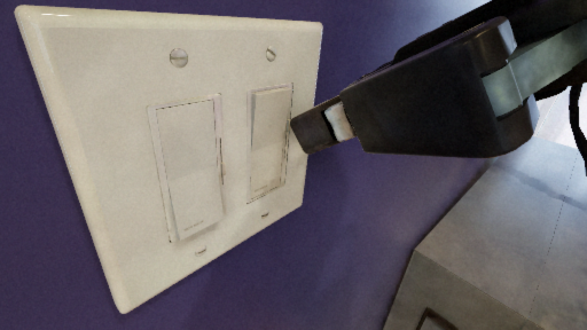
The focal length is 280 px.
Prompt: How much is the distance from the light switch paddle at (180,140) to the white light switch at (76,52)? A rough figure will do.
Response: 4 centimeters

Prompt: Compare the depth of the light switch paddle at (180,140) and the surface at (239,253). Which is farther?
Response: The surface at (239,253)

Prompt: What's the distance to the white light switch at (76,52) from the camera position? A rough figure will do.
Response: 8 centimeters

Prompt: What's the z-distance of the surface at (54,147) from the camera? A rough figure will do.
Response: 9 centimeters

